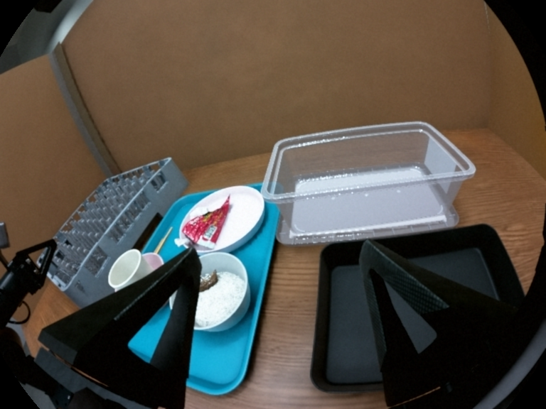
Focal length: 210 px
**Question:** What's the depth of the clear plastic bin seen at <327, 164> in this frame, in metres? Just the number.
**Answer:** 0.417

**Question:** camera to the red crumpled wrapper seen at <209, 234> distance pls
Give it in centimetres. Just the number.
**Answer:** 37.7

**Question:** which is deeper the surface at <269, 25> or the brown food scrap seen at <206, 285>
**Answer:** surface at <269, 25>

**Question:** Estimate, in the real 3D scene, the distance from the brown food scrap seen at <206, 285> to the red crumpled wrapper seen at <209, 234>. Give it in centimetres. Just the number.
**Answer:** 12.4

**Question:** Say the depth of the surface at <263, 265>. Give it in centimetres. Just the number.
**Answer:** 32.2

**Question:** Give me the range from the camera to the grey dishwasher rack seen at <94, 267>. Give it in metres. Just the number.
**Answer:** 0.392

